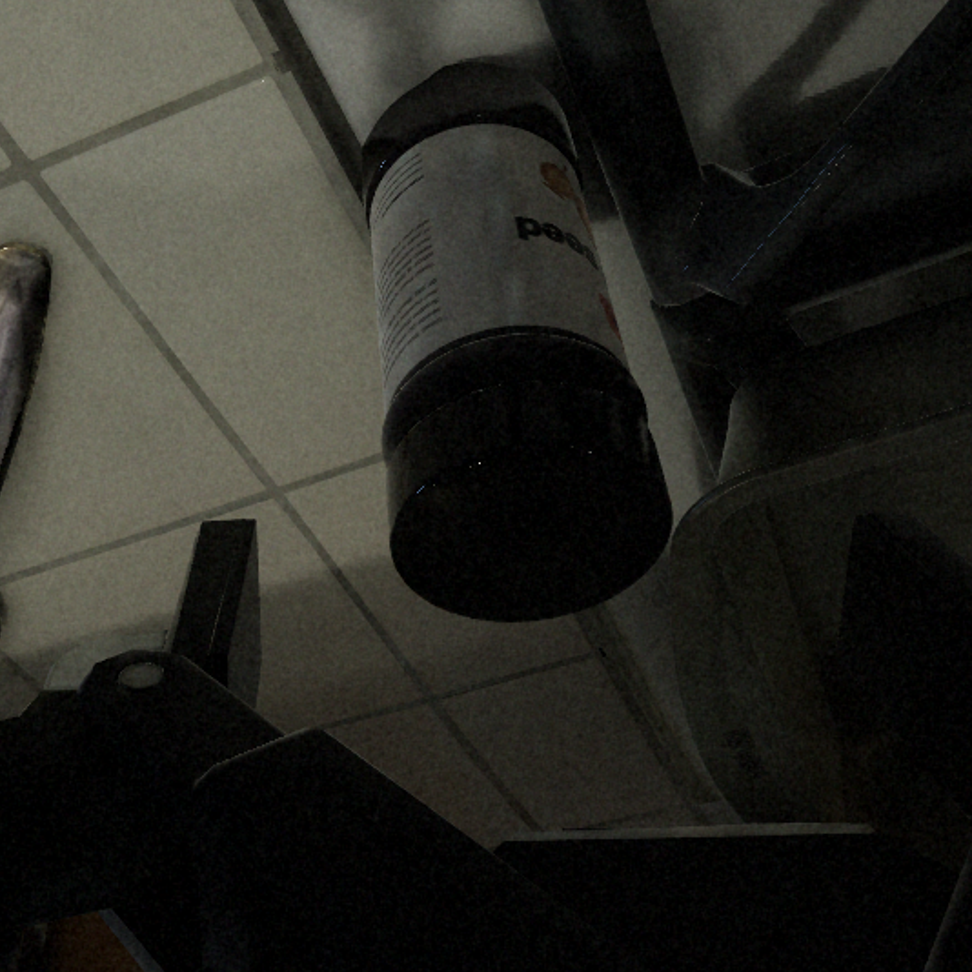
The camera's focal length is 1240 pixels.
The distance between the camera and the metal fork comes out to 292mm.
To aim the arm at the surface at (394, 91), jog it 16mm left and 54mm up.
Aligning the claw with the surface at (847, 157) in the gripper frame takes 70mm right and 43mm up.
